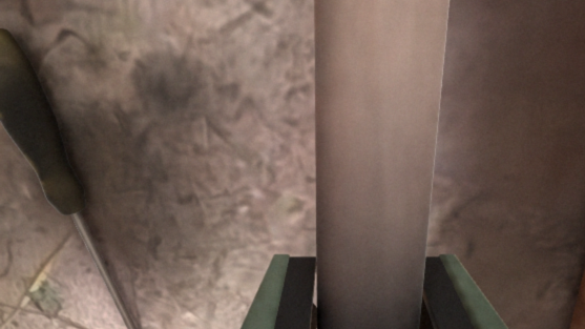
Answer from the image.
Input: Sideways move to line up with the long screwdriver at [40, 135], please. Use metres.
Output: 0.210 m to the left
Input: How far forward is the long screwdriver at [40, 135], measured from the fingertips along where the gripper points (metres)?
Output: 0.148 m
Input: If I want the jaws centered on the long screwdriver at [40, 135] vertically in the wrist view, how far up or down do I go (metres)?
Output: 0.008 m up
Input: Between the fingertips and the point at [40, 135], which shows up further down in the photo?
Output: the fingertips
